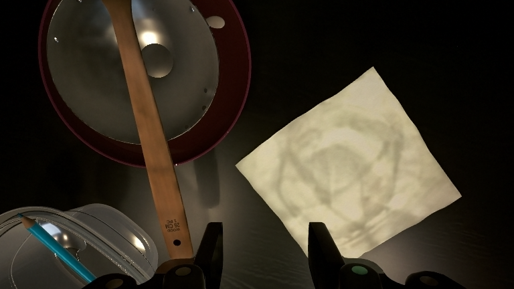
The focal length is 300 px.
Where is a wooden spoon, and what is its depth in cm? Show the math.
Position in the image: (156, 170)
Edge pixels: (137, 131), (162, 124)
Span in pixels = sqrt((162 - 137)^2 + (131 - 124)^2) = 26 px
Physical span: about 1.9 cm
Distance from the camera = focal length * physical span / span in pixels = 300 * 1.9 / 26 = 21.9 cm
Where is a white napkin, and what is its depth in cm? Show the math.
Position in the image: (369, 193)
Edge pixels: (282, 222), (418, 130)
Span in pixels = sqrt((418 - 282)^2 + (222 - 130)^2) = 164 px
Physical span: about 16.2 cm
Distance from the camera = focal length * physical span / span in pixels = 300 * 16.2 / 164 = 29.6 cm
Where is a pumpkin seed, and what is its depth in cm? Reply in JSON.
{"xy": [212, 23], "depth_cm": 26.7}
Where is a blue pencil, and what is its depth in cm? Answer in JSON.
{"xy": [51, 244], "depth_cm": 23.9}
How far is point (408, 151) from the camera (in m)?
0.294
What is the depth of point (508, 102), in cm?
28.3
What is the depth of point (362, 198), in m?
0.305
